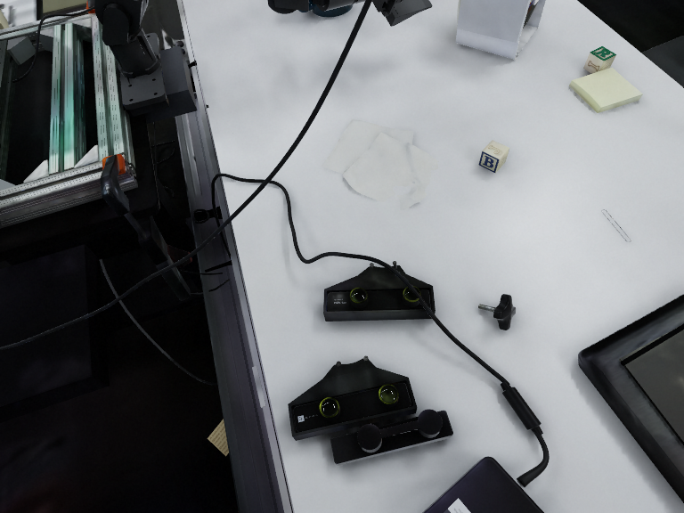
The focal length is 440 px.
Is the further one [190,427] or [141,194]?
[190,427]

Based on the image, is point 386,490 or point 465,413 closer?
point 386,490

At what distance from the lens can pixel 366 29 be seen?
88.6 cm

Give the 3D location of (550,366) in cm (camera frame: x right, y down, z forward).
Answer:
(23.4, 12.3, 49.8)

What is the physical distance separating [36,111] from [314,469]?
0.787m

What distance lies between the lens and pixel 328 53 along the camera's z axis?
0.851m

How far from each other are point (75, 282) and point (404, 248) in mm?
1100

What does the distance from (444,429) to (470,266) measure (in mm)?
213

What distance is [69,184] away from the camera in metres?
0.638

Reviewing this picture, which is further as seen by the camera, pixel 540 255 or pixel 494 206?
pixel 494 206

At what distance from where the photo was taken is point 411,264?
58.4 centimetres

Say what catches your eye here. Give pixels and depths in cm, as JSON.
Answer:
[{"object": "black cable", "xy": [516, 396], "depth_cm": 46.7}, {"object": "small letter block", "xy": [493, 150], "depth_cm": 64.2}, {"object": "yellow sticky notes", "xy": [592, 87], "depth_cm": 72.5}]

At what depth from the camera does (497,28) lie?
0.771 metres

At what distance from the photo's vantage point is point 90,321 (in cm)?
122.3

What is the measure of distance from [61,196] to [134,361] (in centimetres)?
87.0

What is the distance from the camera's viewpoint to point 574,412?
470 millimetres

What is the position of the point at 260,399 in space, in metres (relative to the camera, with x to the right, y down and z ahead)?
(-0.134, 0.235, 0.731)

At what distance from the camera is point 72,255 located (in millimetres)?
1338
